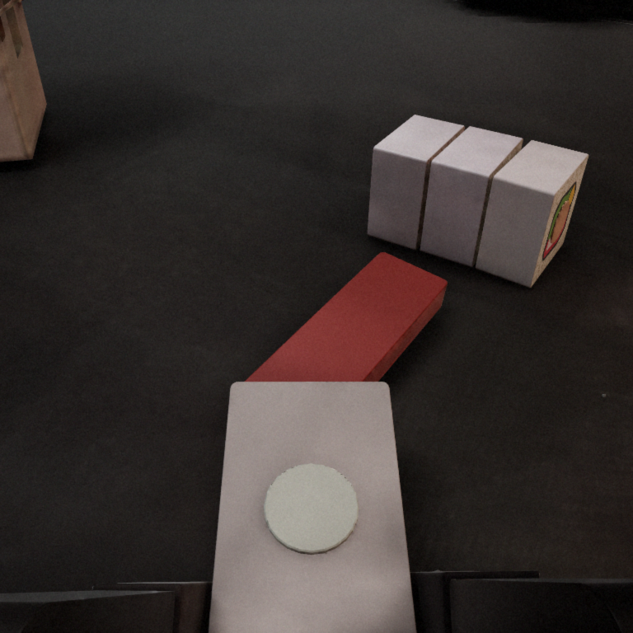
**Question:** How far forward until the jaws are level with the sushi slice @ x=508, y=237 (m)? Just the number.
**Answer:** 0.096

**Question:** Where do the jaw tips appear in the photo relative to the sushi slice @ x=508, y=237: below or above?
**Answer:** below

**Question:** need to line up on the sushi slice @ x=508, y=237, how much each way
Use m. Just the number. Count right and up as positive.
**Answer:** (+0.066, +0.077)

